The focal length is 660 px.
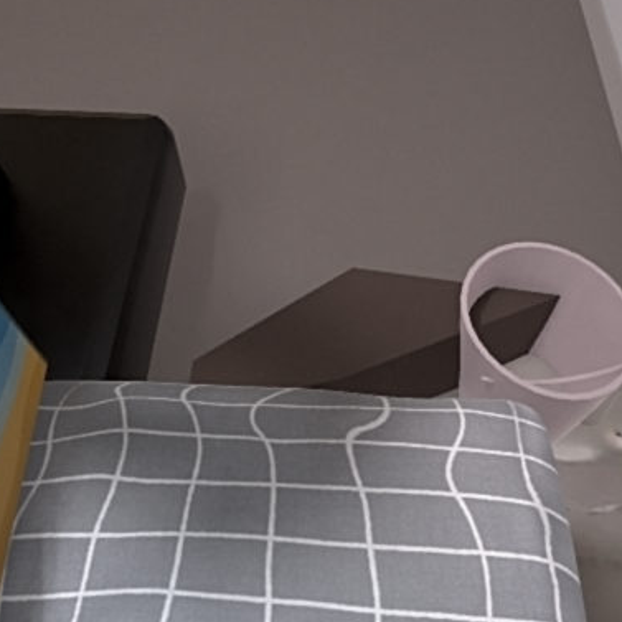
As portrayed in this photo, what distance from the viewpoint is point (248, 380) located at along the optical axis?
35.41 inches

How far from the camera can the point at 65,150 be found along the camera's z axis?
106.5cm

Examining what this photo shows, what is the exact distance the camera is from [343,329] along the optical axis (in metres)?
0.941

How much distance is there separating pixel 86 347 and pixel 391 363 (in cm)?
41.0

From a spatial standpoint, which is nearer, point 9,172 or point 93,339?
point 93,339

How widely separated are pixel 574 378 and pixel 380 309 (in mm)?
288

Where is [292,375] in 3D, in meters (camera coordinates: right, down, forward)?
(-0.020, 0.091, 0.902)

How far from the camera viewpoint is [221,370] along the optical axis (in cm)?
90.9

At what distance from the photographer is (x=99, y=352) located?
869 millimetres

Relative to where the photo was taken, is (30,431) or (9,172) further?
(9,172)

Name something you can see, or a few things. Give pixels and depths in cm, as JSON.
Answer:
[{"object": "pale pink bucket", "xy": [583, 319], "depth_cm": 95.3}]

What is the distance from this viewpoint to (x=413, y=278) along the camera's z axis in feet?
3.238

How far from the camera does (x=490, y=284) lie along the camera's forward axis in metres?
0.963

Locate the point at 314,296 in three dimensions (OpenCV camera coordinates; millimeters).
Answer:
(10, -19, 973)

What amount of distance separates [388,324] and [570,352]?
12.07 inches

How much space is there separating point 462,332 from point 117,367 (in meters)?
0.463

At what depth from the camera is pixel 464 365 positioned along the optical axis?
36.99 inches
